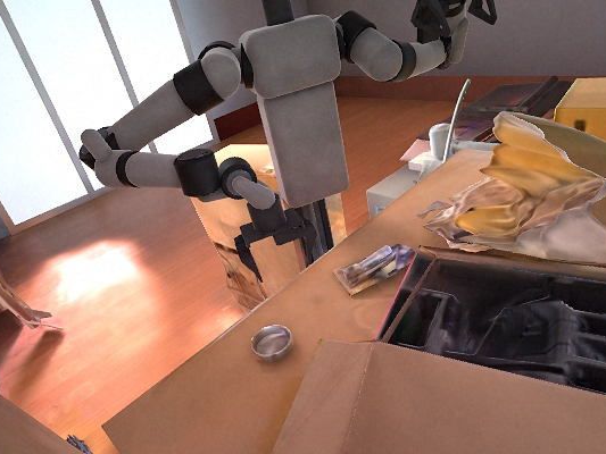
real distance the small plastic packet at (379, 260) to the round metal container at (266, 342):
30.1 centimeters
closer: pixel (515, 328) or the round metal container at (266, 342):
Pixel (515, 328)
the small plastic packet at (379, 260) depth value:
95.3 centimeters
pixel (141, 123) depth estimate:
80.8 centimeters
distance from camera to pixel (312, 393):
62.3 centimeters
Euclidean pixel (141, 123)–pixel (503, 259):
71.5 centimeters
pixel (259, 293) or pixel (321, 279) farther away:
Pixel (259, 293)
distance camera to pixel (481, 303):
76.4 centimeters
